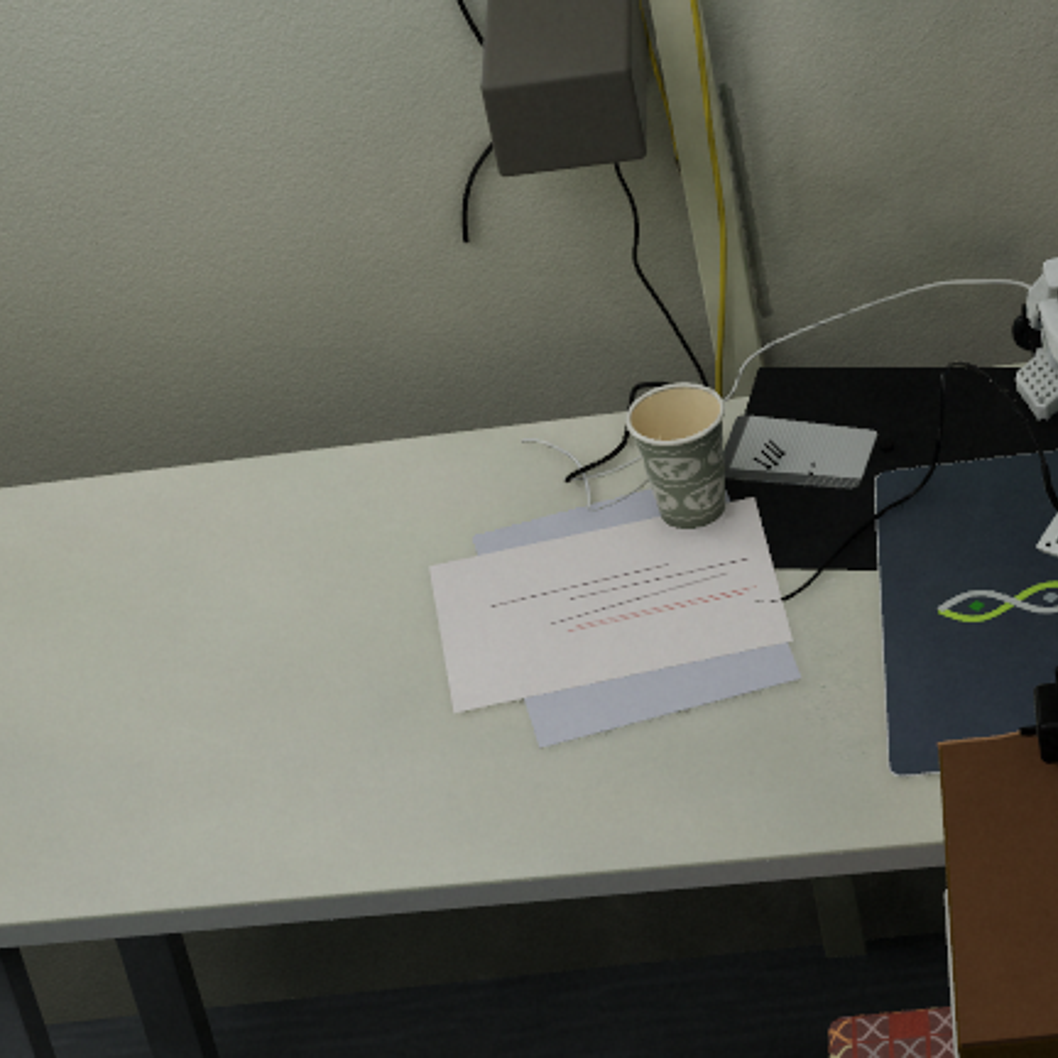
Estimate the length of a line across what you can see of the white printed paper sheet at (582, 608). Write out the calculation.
Actual size ≈ 28.0 cm
Edge pixels: (440, 639), (773, 568)
Apparent size = √((773 - 440)² + (639 - 568)²) = 340 px
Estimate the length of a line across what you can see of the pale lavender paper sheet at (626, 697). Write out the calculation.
Actual size ≈ 21.7 cm
Edge pixels: (531, 723), (793, 653)
Apparent size = √((793 - 531)² + (723 - 653)²) = 271 px
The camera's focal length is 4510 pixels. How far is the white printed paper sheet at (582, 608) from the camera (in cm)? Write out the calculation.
Distance from the camera = focal length × actual size / apparent size = 4510 × 28.0 / 340 = 371.4 cm
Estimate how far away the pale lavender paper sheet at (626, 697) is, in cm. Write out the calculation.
Distance from the camera = focal length × actual size / apparent size = 4510 × 21.7 / 271 = 361.1 cm
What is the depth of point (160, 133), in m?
3.85
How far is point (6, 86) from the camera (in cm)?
383.1
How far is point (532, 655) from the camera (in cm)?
367.2
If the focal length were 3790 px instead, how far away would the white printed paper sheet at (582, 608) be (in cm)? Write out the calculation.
Distance from the camera = focal length × actual size / apparent size = 3790 × 28.0 / 340 = 312.1 cm
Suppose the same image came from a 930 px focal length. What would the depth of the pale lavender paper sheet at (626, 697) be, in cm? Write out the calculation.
Distance from the camera = focal length × actual size / apparent size = 930 × 21.7 / 271 = 74.5 cm
